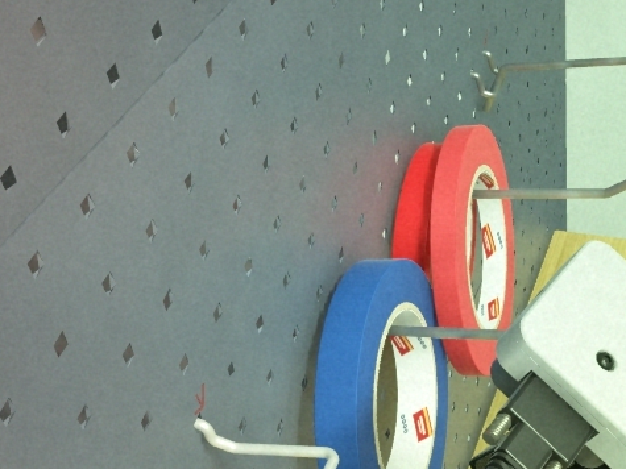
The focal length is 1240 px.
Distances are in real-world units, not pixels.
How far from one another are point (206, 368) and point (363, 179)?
14.2 centimetres

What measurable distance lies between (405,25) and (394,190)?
70 mm

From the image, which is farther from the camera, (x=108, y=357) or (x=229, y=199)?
(x=229, y=199)

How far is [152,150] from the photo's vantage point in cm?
33.3

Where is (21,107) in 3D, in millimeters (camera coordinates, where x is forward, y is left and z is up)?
(277, 64, 28)

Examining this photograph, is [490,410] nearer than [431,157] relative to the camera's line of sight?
No

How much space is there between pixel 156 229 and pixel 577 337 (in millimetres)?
118

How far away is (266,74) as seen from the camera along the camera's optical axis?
0.397 m

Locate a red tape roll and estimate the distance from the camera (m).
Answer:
(459, 157), 0.528 m

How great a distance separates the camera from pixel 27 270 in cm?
28.6

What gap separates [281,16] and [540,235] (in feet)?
1.633

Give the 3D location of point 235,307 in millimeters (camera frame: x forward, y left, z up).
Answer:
(395, 25, -23)

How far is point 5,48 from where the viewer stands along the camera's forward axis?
0.883ft

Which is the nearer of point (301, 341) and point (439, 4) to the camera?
point (301, 341)

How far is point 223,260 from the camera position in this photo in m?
0.383

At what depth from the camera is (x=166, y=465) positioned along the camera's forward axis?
362 mm

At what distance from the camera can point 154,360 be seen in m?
0.348

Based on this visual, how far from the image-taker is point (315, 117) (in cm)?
44.1
